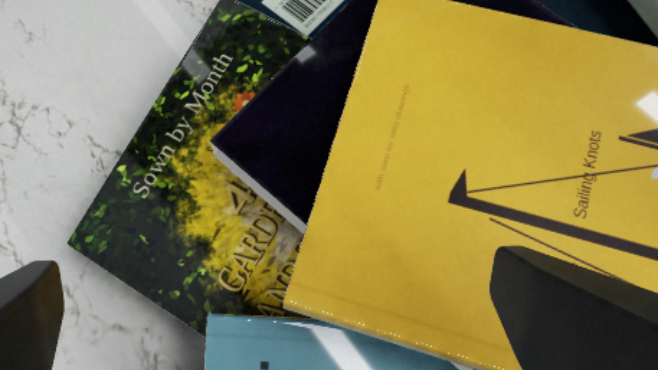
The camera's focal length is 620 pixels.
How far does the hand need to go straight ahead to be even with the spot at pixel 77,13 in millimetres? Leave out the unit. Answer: 295
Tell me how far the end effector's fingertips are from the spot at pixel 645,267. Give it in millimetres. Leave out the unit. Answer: 181
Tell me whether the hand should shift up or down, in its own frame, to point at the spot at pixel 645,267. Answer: down
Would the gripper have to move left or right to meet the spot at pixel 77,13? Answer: left
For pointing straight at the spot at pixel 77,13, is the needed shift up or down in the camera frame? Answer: up
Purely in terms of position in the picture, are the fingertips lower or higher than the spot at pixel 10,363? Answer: higher
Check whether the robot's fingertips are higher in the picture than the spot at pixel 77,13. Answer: no
